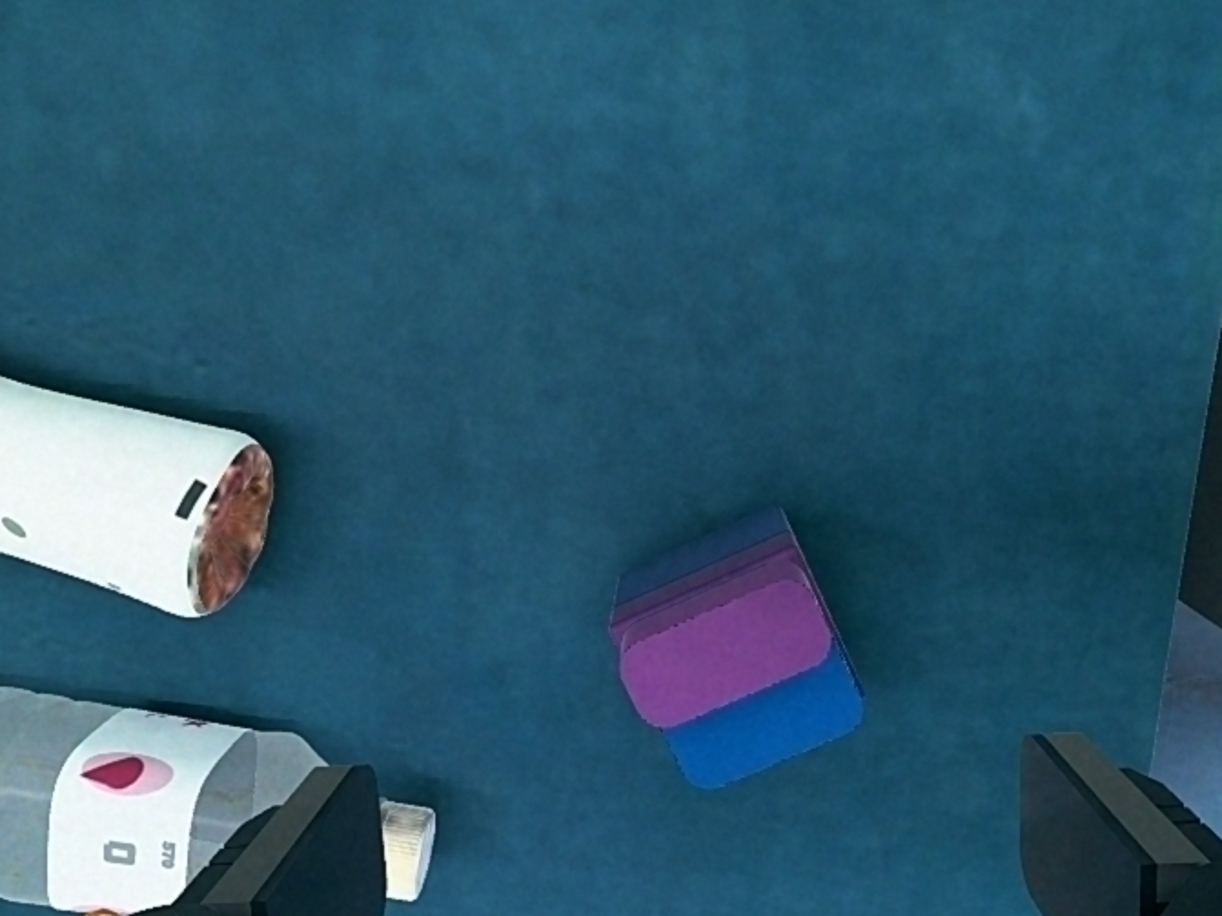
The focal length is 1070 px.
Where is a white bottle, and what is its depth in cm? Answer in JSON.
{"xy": [66, 503], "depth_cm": 32.6}
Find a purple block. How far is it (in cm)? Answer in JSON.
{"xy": [698, 672], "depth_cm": 31.7}
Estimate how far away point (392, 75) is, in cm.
35.4
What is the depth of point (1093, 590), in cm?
39.1
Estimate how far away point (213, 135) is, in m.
0.36
